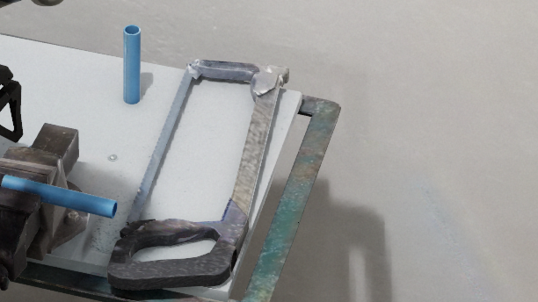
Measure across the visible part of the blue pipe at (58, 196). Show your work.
True span: about 13.3 cm
Edges: (1, 183), (116, 210)
Apparent span = sqrt((116 - 1)^2 + (210 - 183)^2) = 118 px
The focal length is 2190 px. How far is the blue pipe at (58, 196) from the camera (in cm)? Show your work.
Depth = focal length * true span / apparent span = 2190 * 13.3 / 118 = 246.8 cm
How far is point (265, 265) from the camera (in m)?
2.58
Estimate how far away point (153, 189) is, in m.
2.65
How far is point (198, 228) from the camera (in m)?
2.57
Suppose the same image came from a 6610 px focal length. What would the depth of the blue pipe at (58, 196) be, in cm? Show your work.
Depth = focal length * true span / apparent span = 6610 * 13.3 / 118 = 745.0 cm
